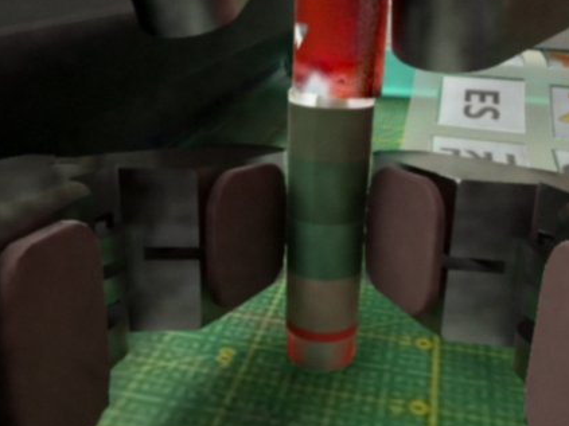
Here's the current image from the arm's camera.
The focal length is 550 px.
**Is the glue stick near column 331, row 214 more remote from the camera than pixel column 175, row 342?**
No

**In the actual world, the red glue cap near column 349, row 39 is how far from the glue stick near column 331, row 214? Round it. Say it as you would aloud.**
Four centimetres

**What is the distance between the camera and the red glue cap near column 349, row 39? Round it. Say it as you would aloud.**
Eleven centimetres

**which of pixel column 23, row 32 and pixel column 129, row 74 does the camera see from farther away**
Pixel column 129, row 74

**Quick one: pixel column 210, row 50 or pixel column 256, row 269, which is farther out from the camera?**
Pixel column 210, row 50

**What's the camera's distance to pixel column 486, row 406? Round it. Say it as you would aloud.**
Thirteen centimetres

**What is the depth value of pixel column 393, row 383? Round it. Say it as you would aloud.**
Fourteen centimetres

